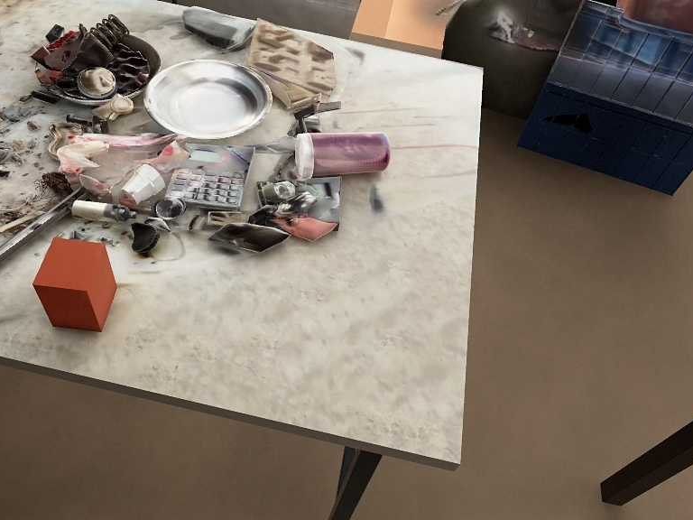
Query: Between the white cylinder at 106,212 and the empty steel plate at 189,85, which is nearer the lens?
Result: white cylinder
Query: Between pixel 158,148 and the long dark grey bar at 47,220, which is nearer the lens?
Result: long dark grey bar at 47,220
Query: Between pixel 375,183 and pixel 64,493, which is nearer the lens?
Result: pixel 375,183
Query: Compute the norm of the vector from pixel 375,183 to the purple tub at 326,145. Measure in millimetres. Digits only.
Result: 125
